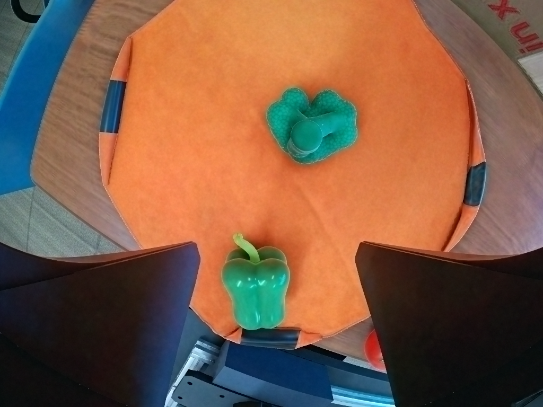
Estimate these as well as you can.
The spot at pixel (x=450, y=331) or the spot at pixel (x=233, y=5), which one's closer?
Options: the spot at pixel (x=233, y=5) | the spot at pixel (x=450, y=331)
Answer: the spot at pixel (x=450, y=331)
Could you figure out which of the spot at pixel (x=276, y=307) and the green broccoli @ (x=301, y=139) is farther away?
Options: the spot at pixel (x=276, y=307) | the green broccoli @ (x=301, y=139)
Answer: the spot at pixel (x=276, y=307)
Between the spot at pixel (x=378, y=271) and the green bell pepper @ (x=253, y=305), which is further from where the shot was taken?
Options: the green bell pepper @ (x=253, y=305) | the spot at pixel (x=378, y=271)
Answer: the green bell pepper @ (x=253, y=305)
